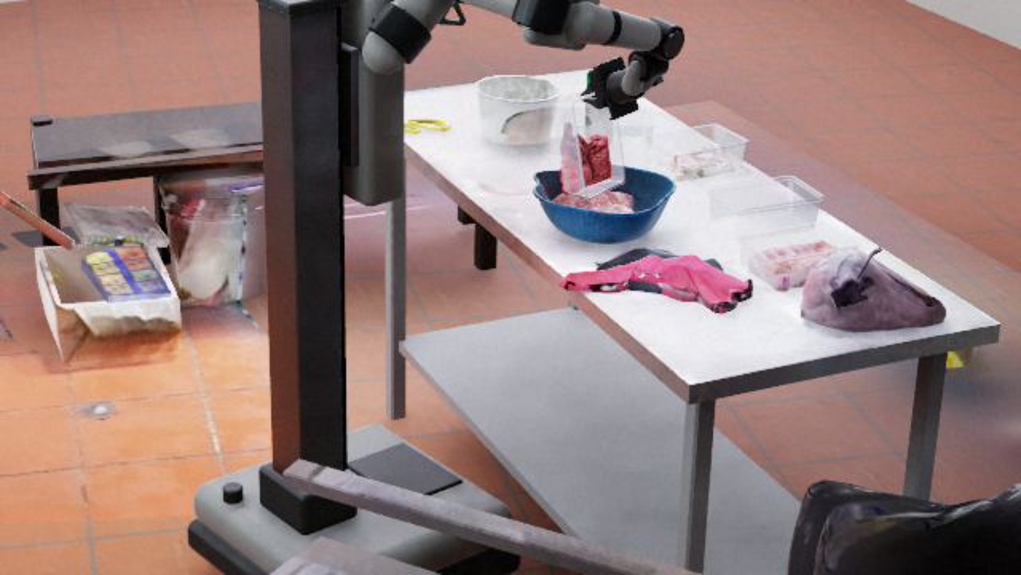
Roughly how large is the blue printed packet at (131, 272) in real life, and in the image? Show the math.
True size ≈ 16.9 cm
Endpoints: (89, 278), (157, 270)
Size in pixels = sqrt((157 - 89)^2 + (278 - 270)^2) = 68 px
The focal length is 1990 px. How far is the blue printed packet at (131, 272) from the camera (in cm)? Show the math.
Depth = focal length * true size / size in pixels = 1990 * 16.9 / 68 = 494.6 cm
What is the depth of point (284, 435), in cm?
376.0
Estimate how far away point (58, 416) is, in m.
4.588
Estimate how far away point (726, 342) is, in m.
3.262
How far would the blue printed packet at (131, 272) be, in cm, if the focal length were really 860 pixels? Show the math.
Depth = focal length * true size / size in pixels = 860 * 16.9 / 68 = 213.7 cm
